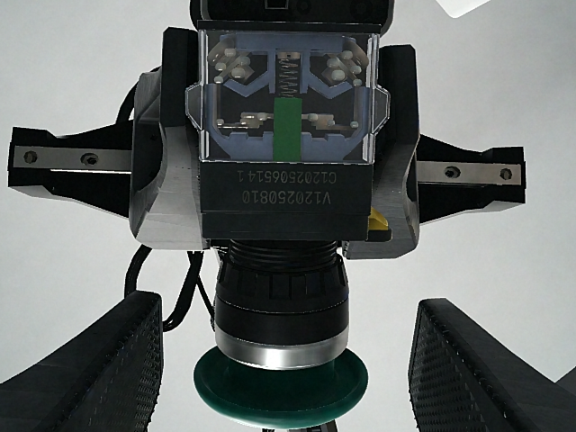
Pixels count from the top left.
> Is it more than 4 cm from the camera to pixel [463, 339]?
yep
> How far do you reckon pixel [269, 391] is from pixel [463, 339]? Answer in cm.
4.0 cm
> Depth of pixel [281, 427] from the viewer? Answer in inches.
4.2 in
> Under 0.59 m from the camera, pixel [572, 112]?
nope
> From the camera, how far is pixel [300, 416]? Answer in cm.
10.5 cm
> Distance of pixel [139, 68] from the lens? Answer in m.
0.743 m
